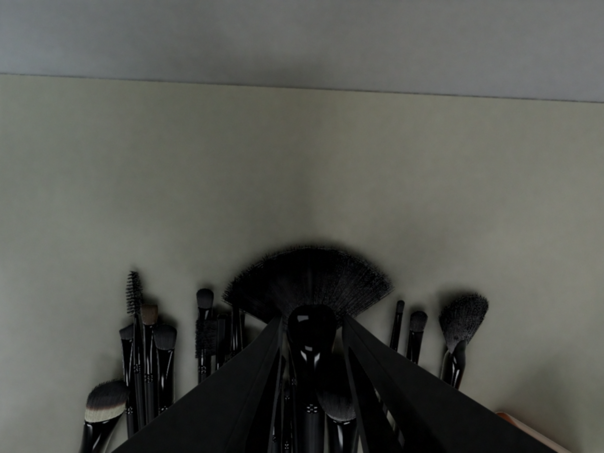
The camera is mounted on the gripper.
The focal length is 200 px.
sideways offset of pixel column 566, row 316 from fingertips (centimeters; use signs: + is left): -14
sideways offset of pixel column 214, row 90 from fingertips (centimeters; use signs: + is left): +5
forward gap from the fingertips along the approach axis to pixel column 214, row 90 (centimeters): 2
